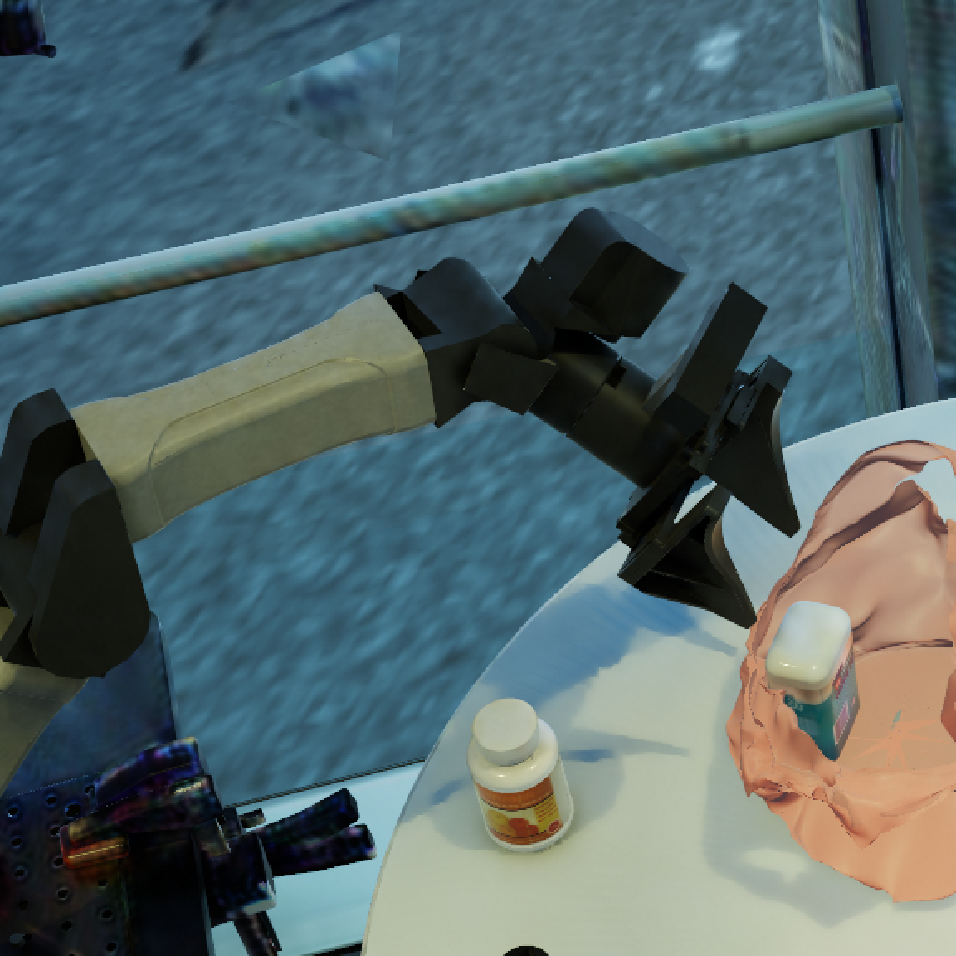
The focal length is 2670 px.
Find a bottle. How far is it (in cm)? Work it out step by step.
Location: (518, 797)
Edges: (478, 801), (565, 775)
Size in pixels = sqrt((565 - 478)^2 + (801 - 775)^2) = 91 px
True size ≈ 5.5 cm
Depth = focal length * true size / size in pixels = 2670 * 5.5 / 91 = 161.4 cm
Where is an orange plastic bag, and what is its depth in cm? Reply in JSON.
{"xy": [912, 787], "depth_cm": 154.0}
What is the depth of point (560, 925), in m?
1.618
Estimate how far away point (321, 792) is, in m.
3.039
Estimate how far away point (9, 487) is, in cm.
140.6
